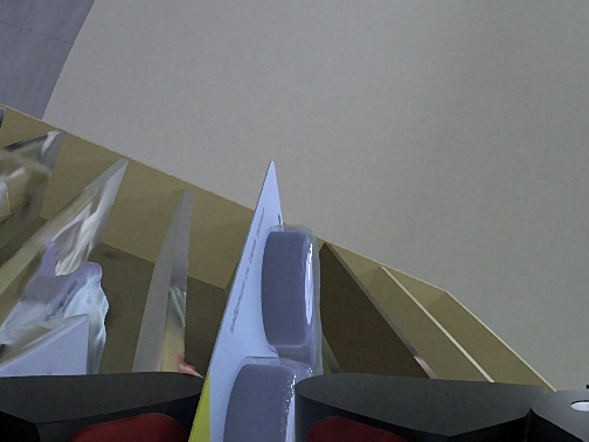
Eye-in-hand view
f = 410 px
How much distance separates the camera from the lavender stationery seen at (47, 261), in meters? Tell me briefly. The z-distance from the camera to the lavender stationery seen at (47, 261) is 0.517m.
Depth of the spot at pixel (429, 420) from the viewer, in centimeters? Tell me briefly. Along the camera's viewing axis, the spot at pixel (429, 420) is 6.4cm out.
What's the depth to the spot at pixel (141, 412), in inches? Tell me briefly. The depth of the spot at pixel (141, 412) is 2.8in.
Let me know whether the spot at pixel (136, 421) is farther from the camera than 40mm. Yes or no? Yes.
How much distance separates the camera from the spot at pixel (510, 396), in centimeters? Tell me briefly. The spot at pixel (510, 396) lies at roughly 7.0cm from the camera.
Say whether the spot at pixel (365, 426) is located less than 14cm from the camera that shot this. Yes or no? Yes.
